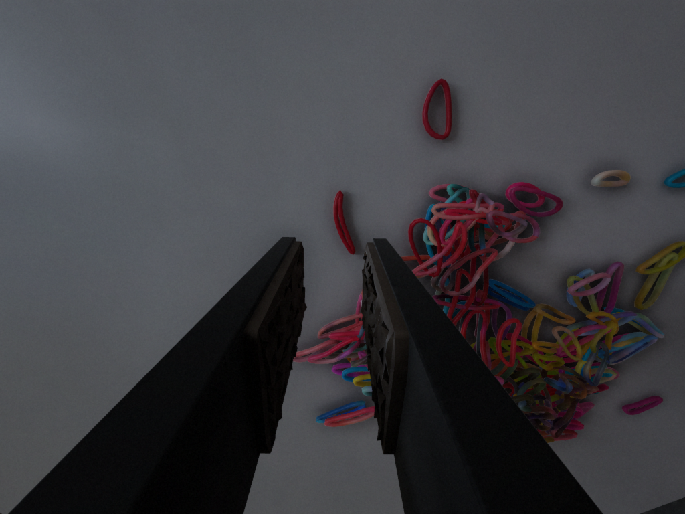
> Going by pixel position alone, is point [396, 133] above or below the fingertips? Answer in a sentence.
Point [396, 133] appears above the fingertips in the picture.
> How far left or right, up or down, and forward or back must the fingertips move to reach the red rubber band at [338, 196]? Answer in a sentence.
To bring the fingertips to the red rubber band at [338, 196], the gripper must move 0.1cm to the right, 2.1cm up and 3.1cm forward.
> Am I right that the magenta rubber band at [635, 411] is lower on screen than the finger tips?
Yes.
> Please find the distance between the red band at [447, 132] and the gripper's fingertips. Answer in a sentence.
Distance from the claw tips to the red band at [447, 132] is estimated at 6.9cm.
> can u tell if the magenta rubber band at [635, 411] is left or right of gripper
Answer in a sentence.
The lateral correction needed for the magenta rubber band at [635, 411] is to the right.
